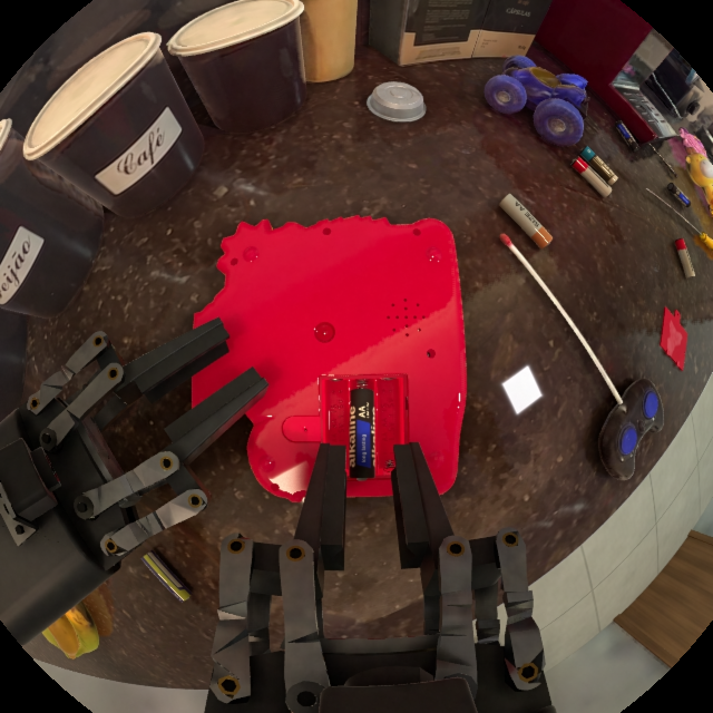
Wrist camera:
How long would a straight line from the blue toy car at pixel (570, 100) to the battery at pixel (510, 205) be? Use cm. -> Close to 15.9cm.
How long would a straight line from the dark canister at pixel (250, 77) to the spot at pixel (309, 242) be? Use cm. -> Close to 15.1cm.
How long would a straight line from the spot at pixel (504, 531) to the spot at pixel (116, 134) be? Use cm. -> Close to 29.1cm.
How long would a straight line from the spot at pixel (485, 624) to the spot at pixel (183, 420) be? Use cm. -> Close to 14.9cm.
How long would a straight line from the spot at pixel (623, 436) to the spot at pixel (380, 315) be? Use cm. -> Close to 21.0cm.
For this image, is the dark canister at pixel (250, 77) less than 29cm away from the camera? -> Yes.
